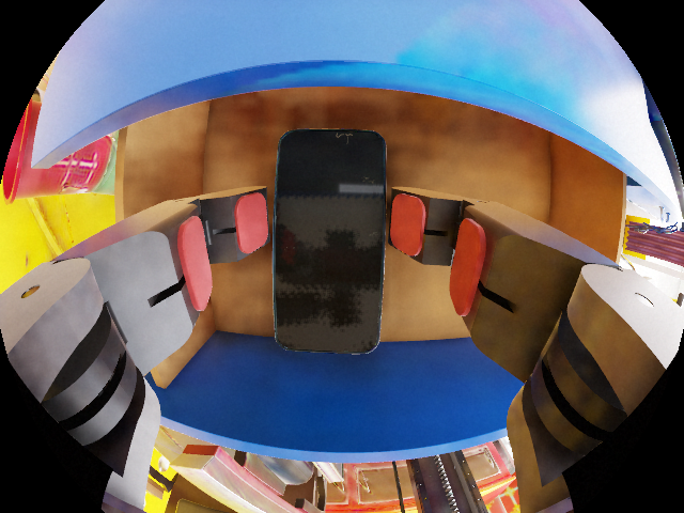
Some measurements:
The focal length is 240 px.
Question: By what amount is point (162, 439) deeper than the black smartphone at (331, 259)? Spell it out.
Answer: nineteen centimetres

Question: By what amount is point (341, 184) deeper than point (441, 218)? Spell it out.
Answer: four centimetres

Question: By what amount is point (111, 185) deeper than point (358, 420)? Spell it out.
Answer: thirty-three centimetres

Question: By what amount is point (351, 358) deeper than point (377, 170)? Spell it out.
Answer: four centimetres

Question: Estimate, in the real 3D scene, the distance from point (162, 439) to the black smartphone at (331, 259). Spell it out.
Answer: sixty-seven centimetres

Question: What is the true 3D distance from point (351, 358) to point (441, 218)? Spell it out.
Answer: fifteen centimetres

